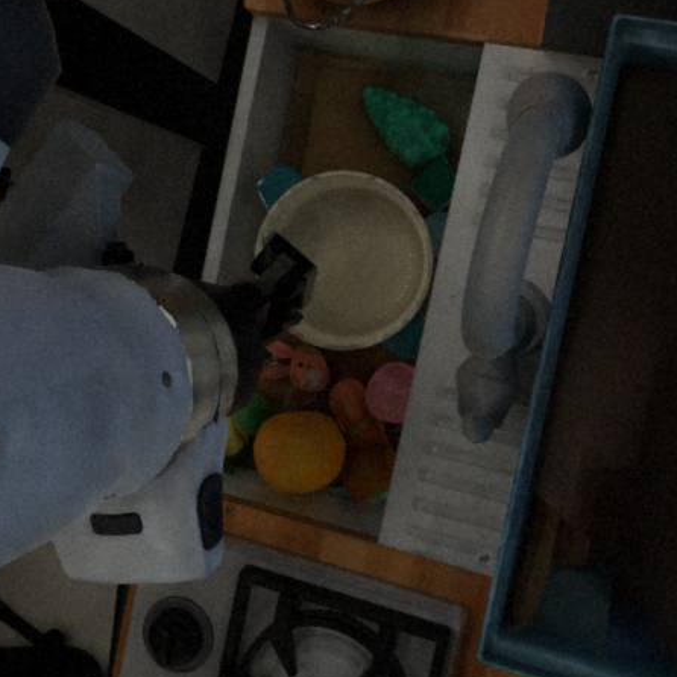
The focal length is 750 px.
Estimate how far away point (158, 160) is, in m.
1.131
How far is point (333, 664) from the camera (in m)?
0.469
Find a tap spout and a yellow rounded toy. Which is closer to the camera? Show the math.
Tap spout: at (545, 120), depth ≈ 26.3 cm
Yellow rounded toy: at (283, 442), depth ≈ 51.5 cm
Compare the depths: 26.3 < 51.5
Answer: tap spout
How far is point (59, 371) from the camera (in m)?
0.194
